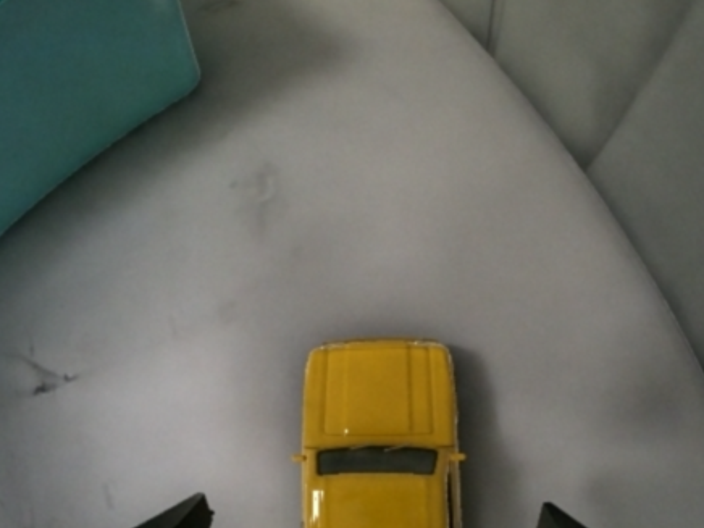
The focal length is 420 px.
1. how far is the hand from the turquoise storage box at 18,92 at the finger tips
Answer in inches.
Roughly 8.3 inches
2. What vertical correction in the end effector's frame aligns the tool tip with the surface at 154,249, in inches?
2.1 inches up
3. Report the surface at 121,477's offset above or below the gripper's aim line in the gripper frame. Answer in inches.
1.0 inches down
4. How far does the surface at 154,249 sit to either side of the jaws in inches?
3.8 inches left
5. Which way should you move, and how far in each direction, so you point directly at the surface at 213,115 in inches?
3.4 inches left, 4.5 inches up
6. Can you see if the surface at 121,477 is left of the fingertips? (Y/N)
Y
